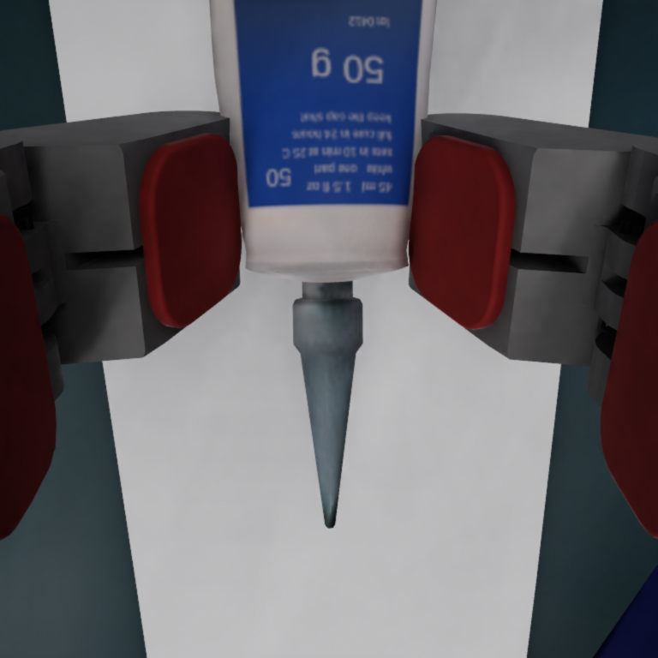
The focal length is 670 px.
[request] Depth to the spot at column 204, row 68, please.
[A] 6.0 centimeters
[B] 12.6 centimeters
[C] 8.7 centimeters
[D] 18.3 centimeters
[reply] D
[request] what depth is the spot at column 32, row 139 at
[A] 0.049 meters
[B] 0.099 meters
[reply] B
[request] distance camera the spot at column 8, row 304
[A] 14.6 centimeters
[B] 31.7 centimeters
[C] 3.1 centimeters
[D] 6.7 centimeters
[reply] D
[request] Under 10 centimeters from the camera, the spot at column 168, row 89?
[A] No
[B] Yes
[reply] A
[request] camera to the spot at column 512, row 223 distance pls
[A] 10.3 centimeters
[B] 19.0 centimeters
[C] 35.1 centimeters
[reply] A
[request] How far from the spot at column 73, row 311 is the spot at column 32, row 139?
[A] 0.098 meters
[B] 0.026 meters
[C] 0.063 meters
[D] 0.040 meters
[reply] B
